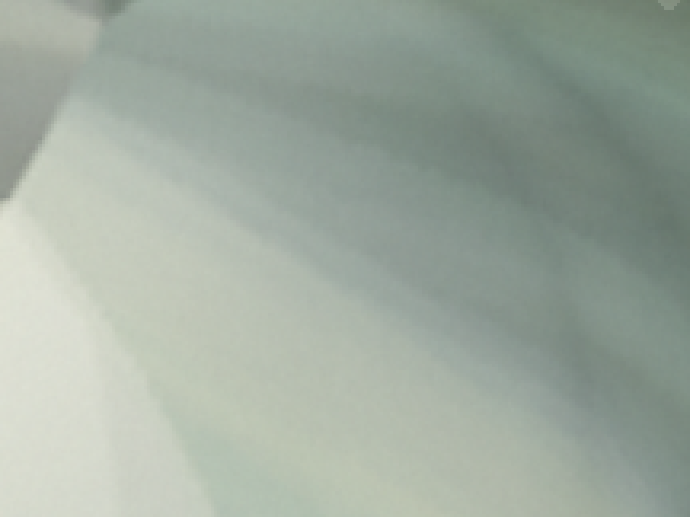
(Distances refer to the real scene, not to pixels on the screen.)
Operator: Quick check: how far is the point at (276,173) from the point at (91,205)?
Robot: About 1.7cm.
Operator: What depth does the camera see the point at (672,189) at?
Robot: Estimated at 24.7cm.
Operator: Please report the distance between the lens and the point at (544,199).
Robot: 25.6cm or so.
